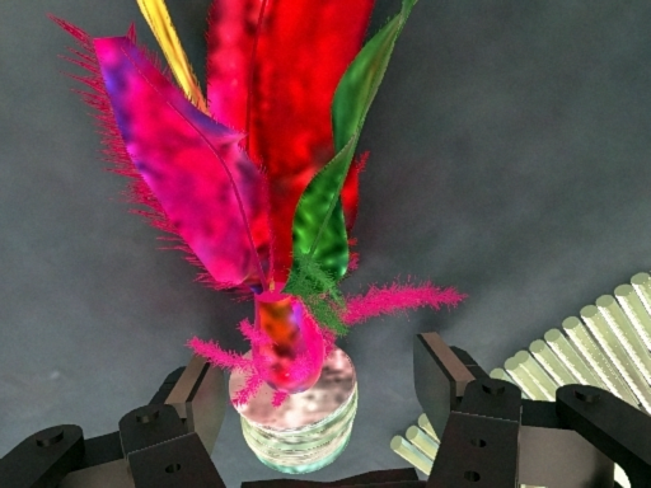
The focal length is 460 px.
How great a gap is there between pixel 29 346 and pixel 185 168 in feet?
0.358

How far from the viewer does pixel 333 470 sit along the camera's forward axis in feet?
0.634

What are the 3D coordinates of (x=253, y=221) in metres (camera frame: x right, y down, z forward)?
(-0.017, -0.005, 0.107)

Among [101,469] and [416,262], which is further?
[416,262]

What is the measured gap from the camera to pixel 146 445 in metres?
0.092

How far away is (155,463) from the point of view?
77 mm

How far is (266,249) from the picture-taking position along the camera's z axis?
0.114 m

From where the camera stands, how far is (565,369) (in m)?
0.172

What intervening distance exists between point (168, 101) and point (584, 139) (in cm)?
12.2

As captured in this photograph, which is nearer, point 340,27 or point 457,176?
point 340,27

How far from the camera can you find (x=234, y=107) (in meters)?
0.108

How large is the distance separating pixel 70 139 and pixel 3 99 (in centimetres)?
1.8

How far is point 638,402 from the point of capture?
0.605 feet

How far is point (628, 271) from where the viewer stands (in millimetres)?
161

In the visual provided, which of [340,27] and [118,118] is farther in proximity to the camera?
[340,27]

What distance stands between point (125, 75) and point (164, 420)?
71 millimetres

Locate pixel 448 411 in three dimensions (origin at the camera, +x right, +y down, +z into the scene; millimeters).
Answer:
(31, 42, 115)

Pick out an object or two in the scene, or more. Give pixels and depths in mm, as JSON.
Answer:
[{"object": "colourful feathery ornament", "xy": [284, 244], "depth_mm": 125}]
